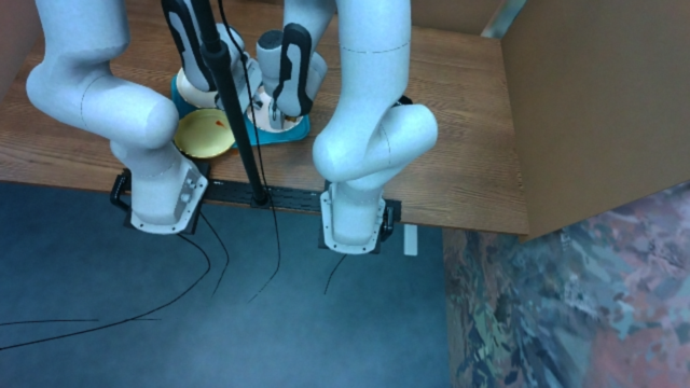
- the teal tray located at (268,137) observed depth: 104.2 centimeters.
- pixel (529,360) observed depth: 100.1 centimeters.
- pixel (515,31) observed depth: 121.7 centimeters.
